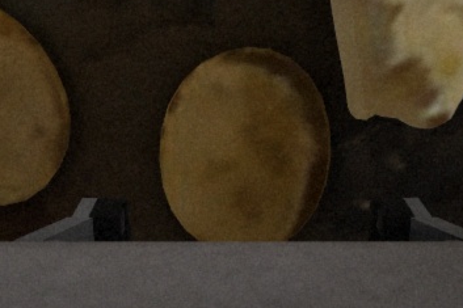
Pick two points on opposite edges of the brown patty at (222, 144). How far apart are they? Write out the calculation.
Real size ≈ 7.0 cm
Edges: (160, 144), (330, 144)
Apparent size = 330 - 160 = 170 px
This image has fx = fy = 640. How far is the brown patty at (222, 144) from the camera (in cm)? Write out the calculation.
Distance from the camera = focal length * real size / apparent size = 640 * 7.0 / 170 = 26.4 cm
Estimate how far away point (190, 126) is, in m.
0.26
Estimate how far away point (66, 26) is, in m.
0.26
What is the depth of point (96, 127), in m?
0.27
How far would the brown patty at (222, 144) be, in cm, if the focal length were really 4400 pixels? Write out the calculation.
Distance from the camera = focal length * real size / apparent size = 4400 * 7.0 / 170 = 181.2 cm
